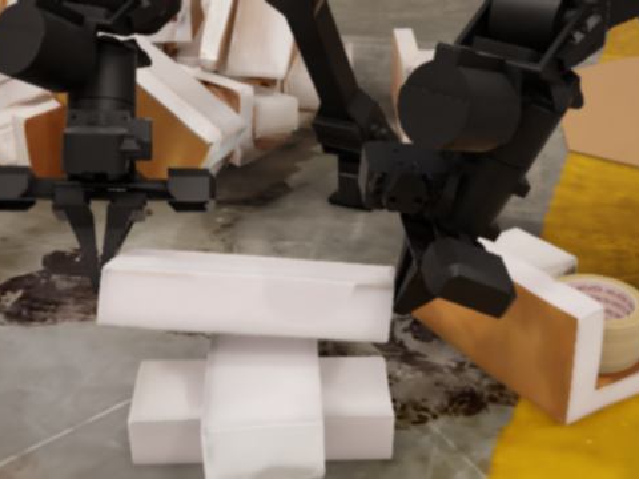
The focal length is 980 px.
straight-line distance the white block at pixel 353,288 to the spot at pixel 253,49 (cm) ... 72.7
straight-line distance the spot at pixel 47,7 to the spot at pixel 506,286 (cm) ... 40.0
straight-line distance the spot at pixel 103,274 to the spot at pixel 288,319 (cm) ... 14.7
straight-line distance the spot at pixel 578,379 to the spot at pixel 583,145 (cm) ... 67.8
